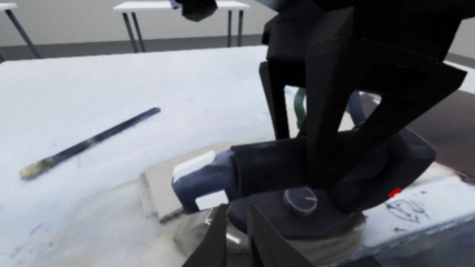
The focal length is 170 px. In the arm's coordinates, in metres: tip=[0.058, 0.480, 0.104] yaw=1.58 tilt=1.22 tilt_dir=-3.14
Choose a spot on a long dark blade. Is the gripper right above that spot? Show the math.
Long dark blade: pixel (27, 171)
Going straight down, the gripper lands at: (231, 256)
Offset right in the image ≈ -0.274 m
Offset up in the image ≈ 0.105 m
Image right, in the arm's axes = (cos(yaw), sin(yaw)) = (cos(1.58), sin(1.58)) = (-0.009, 1.000)
Image up, in the arm's axes = (-sin(yaw), cos(yaw)) = (-1.000, -0.009)
Move = offset right × image right + offset up × image up = -0.274 × (-0.009, 1.000) + 0.105 × (-1.000, -0.009) = (-0.103, -0.275) m
Goal = tip + move = (0.058, 0.480) + (-0.103, -0.275) = (-0.045, 0.205) m
Length of the move = √((-0.103)² + (-0.275)²) = 0.294 m
Lined up (within 0.02 m)? 0.294 ≥ 0.02, so no
